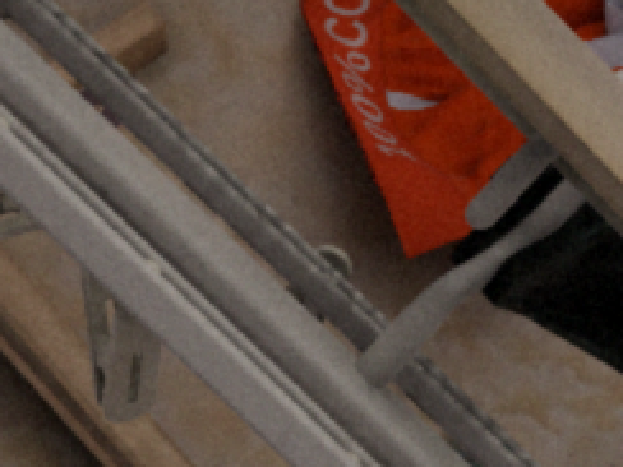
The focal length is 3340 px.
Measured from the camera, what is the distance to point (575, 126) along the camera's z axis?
752 millimetres

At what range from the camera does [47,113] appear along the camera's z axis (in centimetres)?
82.1

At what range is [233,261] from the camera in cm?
82.2

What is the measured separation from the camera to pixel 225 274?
0.815 metres

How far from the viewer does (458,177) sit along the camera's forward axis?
1.393m

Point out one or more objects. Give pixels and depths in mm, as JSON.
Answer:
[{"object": "wooden drying rack stand", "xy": [621, 154], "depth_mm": 749}]

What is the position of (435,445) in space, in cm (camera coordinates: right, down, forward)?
(3.0, 5.2, 82.1)

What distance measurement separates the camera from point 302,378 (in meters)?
0.812

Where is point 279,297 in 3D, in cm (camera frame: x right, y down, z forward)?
(-0.8, 1.6, 82.6)

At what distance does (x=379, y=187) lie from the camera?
137.5 centimetres

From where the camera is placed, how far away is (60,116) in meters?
0.821
